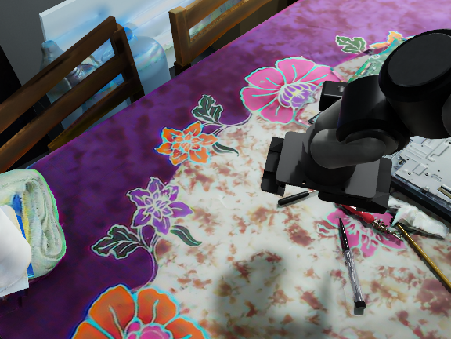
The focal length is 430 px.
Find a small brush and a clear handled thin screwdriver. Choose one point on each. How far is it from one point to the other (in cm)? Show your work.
Small brush: pixel (422, 254), depth: about 57.6 cm
Clear handled thin screwdriver: pixel (351, 268), depth: about 57.2 cm
Offset across the image: about 9.7 cm
Depth offset = 57.6 - 57.2 = 0.4 cm
Total distance = sqrt(offset across the image^2 + depth offset^2) = sqrt(9.7^2 + 0.4^2) = 9.7 cm
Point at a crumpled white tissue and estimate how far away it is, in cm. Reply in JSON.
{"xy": [420, 224], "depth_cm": 59.6}
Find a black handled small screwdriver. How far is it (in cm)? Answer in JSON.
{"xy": [290, 200], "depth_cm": 65.5}
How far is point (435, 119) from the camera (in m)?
0.311
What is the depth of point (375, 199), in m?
0.459
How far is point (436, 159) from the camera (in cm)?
64.2
